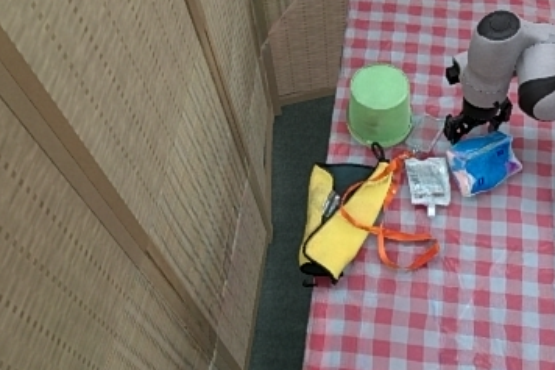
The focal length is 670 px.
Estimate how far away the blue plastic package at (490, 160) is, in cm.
139.3
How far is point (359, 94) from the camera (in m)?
1.36
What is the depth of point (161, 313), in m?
1.23
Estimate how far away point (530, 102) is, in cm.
113.2
